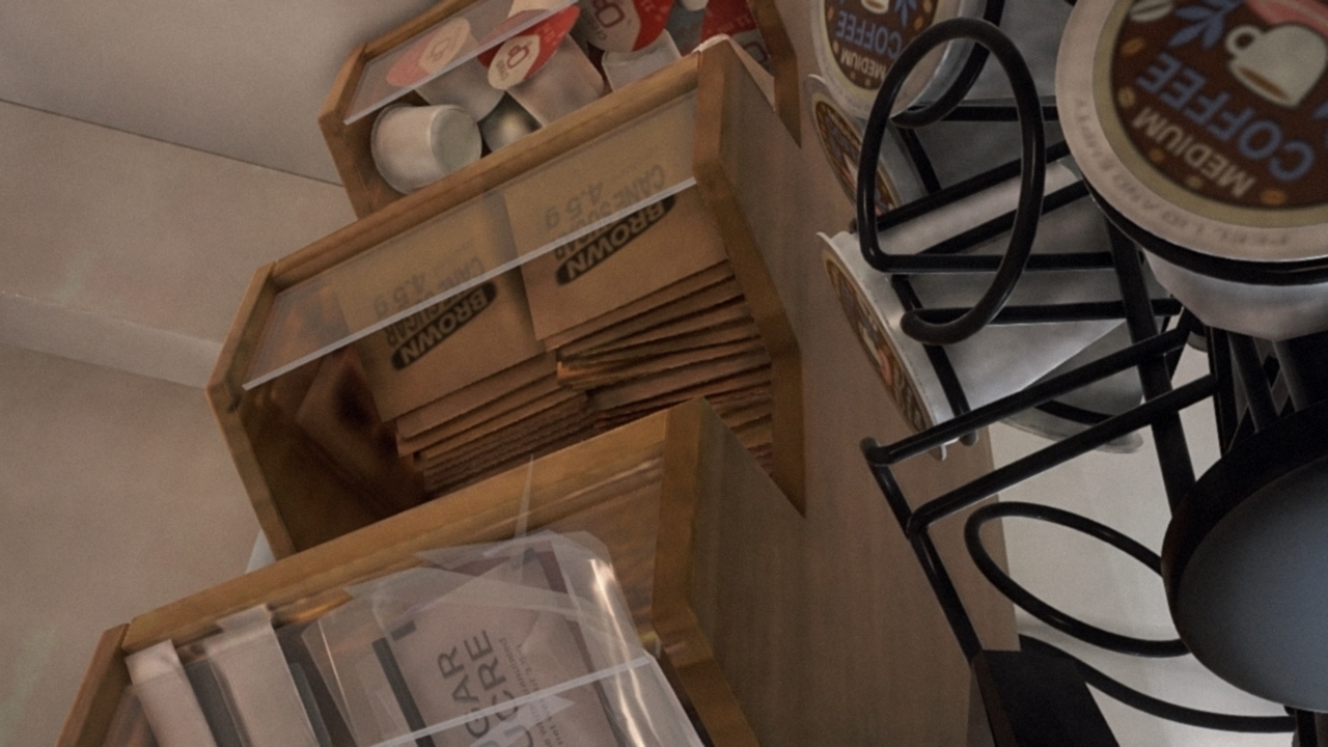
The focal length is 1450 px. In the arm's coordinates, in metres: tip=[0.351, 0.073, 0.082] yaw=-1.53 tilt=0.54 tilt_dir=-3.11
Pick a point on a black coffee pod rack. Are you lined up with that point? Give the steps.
Black coffee pod rack: pixel (1224, 538)
Going straight down, the gripper lands at: (931, 93)
Gap right in the image ≈ 0.034 m
Gap up in the image ≈ -0.007 m
Image right, in the arm's axes = (cos(yaw), sin(yaw)) = (cos(-1.53), sin(-1.53)) = (0.041, -0.999)
Image up, in the arm's axes = (-sin(yaw), cos(yaw)) = (0.999, 0.041)
Move = gap right * image right + gap up * image up = 0.034 * (0.041, -0.999) + (-0.007) * (0.999, 0.041) = (-0.006, -0.034) m
Target = tip + move = (0.351, 0.073) + (-0.006, -0.034) = (0.345, 0.039) m
Distance to move = sqrt((-0.006)^2 + (-0.034)^2) = 0.035 m
Lined up (within 0.02 m)? 0.035 >= 0.02, so no
